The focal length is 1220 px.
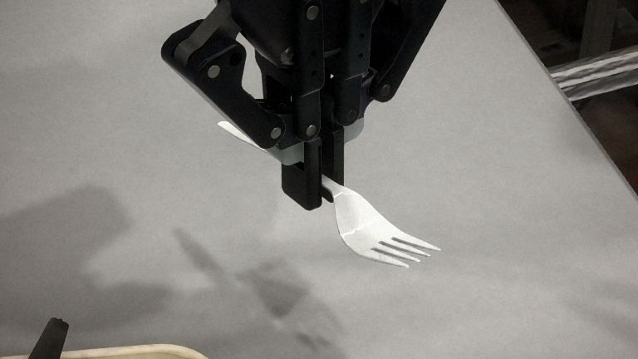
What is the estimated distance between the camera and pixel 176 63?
46.6cm

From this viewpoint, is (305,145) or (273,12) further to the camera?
(305,145)

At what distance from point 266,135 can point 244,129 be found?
12 millimetres

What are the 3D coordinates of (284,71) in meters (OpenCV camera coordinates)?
(-0.014, -0.044, 0.495)

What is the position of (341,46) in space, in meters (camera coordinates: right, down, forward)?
(0.009, -0.054, 0.500)

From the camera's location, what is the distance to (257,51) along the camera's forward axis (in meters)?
0.508

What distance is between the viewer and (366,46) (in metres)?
0.499

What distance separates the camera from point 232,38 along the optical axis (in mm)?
466

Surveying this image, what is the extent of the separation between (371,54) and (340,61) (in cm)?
4.1

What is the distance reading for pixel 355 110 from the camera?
0.519m

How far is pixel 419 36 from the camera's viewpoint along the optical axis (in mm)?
521

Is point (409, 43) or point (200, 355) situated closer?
point (200, 355)

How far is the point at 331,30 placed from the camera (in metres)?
0.492

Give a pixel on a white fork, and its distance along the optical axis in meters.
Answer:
(362,219), 0.525 meters

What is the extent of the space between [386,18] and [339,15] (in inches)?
1.91

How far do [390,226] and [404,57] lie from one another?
72 millimetres

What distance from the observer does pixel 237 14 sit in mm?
462

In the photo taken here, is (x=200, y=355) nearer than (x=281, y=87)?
Yes
